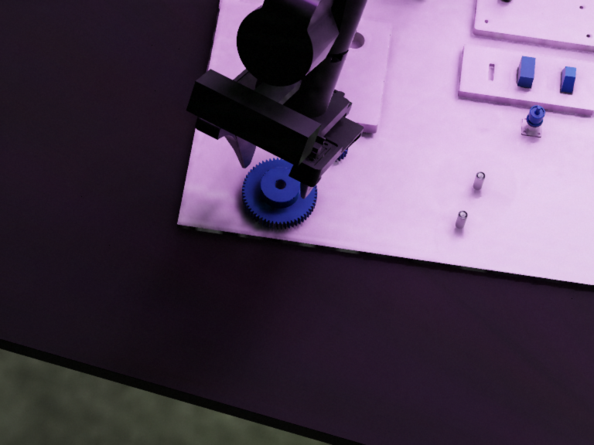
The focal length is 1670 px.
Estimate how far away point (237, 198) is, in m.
1.383
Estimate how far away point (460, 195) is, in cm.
139.6
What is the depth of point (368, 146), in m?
1.412
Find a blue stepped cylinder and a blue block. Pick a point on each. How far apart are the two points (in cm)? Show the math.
Blue stepped cylinder: at (534, 118), depth ≈ 140.4 cm
Blue block: at (527, 74), depth ≈ 142.3 cm
Offset in the image plane ≈ 3.9 cm
Depth offset = 142.3 - 140.4 = 1.9 cm
Total distance = √(offset in the image plane² + depth offset²) = √(3.9² + 1.9²) = 4.3 cm
